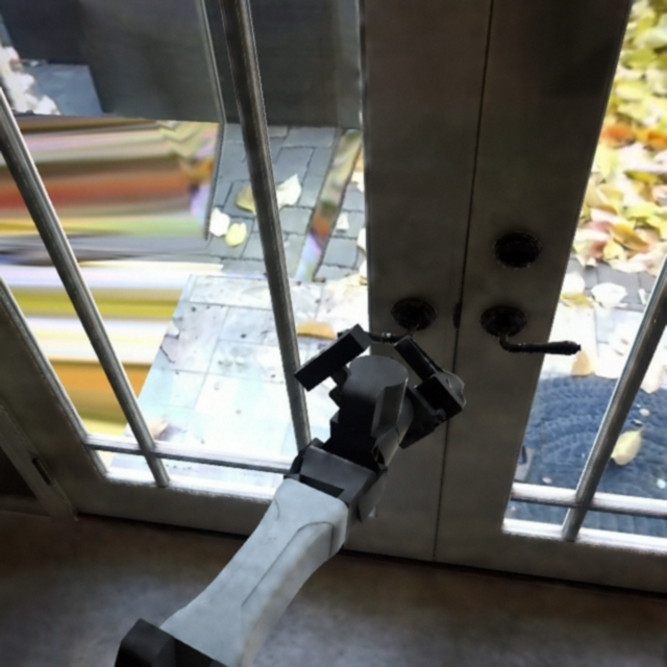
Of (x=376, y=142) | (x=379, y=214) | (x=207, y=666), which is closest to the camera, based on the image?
(x=207, y=666)

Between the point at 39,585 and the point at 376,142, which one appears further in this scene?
the point at 39,585

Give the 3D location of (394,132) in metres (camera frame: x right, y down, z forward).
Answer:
(0.073, -0.240, 0.893)

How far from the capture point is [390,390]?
2.265 ft

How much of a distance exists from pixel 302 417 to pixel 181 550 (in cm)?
67.3

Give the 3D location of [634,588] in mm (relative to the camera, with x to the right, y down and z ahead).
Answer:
(685, 581, 1698)

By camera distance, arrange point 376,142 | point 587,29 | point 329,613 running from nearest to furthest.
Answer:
point 587,29 → point 376,142 → point 329,613

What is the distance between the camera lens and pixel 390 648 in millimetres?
1672

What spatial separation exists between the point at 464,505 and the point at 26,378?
3.017 ft

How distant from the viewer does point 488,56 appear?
802 mm

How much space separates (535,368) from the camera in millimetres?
1176

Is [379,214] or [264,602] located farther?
[379,214]

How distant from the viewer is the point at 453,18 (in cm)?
77.6

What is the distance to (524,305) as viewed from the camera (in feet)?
3.53

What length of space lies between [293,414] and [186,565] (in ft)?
2.19

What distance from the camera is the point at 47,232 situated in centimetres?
113.5

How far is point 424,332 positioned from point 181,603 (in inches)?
40.07

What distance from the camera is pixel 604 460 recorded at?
4.374 feet

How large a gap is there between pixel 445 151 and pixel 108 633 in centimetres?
140.1

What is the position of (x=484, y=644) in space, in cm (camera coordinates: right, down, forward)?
(33.7, 69.6, 166.6)

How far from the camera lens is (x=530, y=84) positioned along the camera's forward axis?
0.82 meters

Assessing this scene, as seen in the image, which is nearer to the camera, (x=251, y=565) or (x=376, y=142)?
(x=251, y=565)

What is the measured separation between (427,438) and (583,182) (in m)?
0.62
